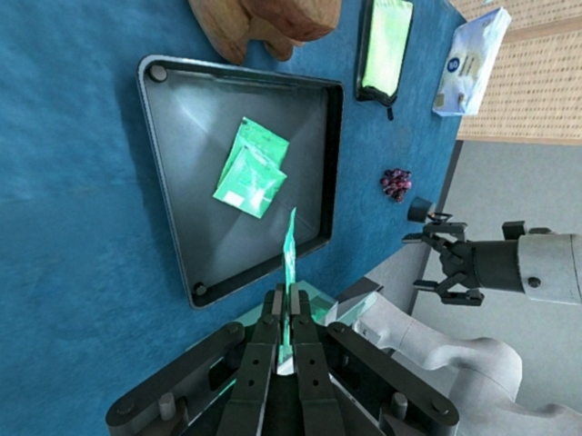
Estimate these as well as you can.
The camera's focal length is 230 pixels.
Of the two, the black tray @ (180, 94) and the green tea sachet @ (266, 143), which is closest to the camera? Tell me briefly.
The black tray, I think.
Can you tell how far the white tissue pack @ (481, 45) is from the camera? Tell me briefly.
Roughly 55.9 cm.
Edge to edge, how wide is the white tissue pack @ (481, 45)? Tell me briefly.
12.6 cm or so.
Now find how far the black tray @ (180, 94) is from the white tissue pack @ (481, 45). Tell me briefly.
Roughly 73.2 cm.
